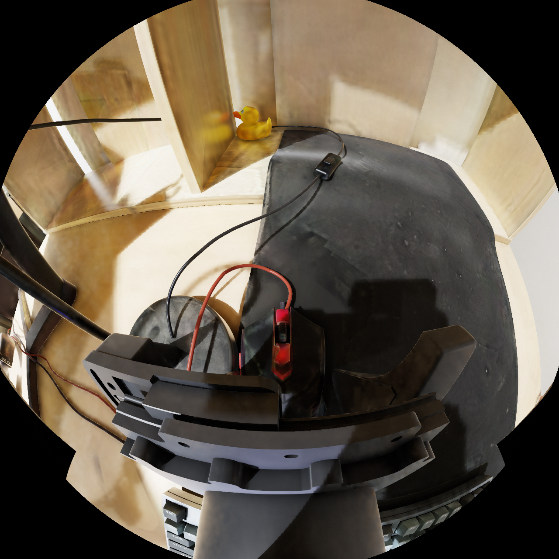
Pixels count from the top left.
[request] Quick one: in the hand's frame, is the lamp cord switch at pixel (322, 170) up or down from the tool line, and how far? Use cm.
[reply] The gripper should go 16.6 cm up.
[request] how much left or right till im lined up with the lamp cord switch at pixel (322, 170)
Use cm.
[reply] It comes to 4.4 cm right.
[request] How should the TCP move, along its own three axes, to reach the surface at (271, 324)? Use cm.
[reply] Shift 1.2 cm left, 3.4 cm up and 2.5 cm forward.
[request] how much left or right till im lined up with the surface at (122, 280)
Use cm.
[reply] It comes to 21.7 cm left.
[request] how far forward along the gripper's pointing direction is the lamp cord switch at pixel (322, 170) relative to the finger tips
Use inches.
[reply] 5.6 in forward.
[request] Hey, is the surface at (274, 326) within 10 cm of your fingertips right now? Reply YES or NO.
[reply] YES
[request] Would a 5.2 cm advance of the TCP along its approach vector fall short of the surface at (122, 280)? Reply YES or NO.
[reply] YES
